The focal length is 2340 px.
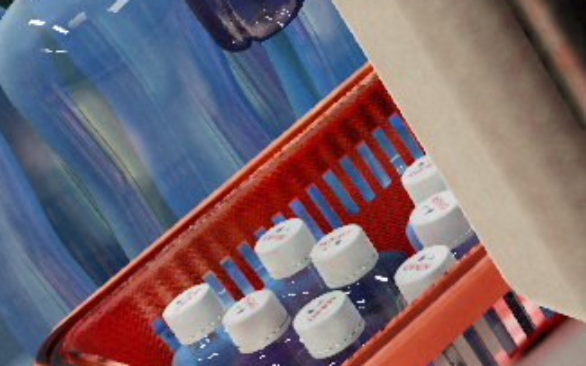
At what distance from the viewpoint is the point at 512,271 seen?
84.2 cm

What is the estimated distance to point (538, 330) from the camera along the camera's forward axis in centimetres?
113.1

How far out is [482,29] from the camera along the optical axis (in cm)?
75.7

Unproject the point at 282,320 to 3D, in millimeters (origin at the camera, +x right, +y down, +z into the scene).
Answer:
(-6, 72, 1231)

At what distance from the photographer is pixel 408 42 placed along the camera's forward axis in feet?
2.555

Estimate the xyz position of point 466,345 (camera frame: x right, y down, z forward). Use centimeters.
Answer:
(8.2, 7.7, 110.8)

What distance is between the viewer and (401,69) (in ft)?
2.631

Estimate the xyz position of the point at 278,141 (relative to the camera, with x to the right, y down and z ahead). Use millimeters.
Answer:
(-9, -25, 1384)

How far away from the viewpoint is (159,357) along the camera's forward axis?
133.0cm

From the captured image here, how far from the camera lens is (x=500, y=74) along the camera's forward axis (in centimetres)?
76.3

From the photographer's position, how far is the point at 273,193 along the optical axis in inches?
53.68

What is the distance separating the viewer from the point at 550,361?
113.6 cm

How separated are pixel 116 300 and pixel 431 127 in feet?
1.752

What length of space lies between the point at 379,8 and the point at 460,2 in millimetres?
37

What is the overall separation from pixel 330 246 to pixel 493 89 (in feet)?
1.587
